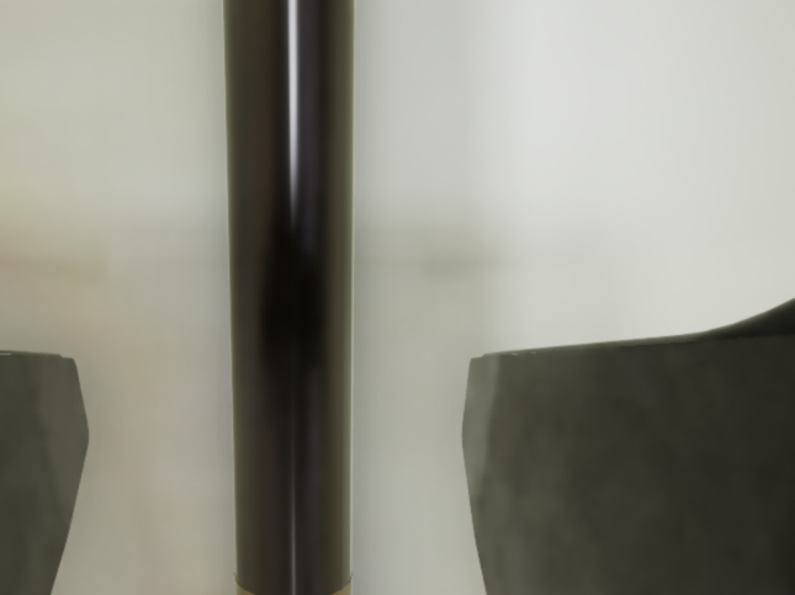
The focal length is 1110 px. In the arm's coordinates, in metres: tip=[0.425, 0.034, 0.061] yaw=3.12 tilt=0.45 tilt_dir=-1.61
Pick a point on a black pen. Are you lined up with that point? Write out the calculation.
Black pen: at (284, 283)
Spot straight below the gripper: (277, 363)
Error right in the picture: about 0.001 m
Error up in the picture: about 0.010 m
Picture right, in the arm's axes = (cos(yaw), sin(yaw)) = (cos(3.12), sin(3.12)) = (-1.000, 0.022)
Picture up, in the arm's axes = (-sin(yaw), cos(yaw)) = (-0.022, -1.000)
Move = error right * picture right + error up * picture up = 0.001 * (-1.000, 0.022) + 0.010 * (-0.022, -1.000) = (-0.001, -0.010) m
Goal = tip + move = (0.425, 0.034) + (-0.001, -0.010) = (0.424, 0.024) m
Distance to move = sqrt((-0.001)^2 + (-0.010)^2) = 0.010 m
Lined up (within 0.02 m)? 0.010 < 0.02, so yes
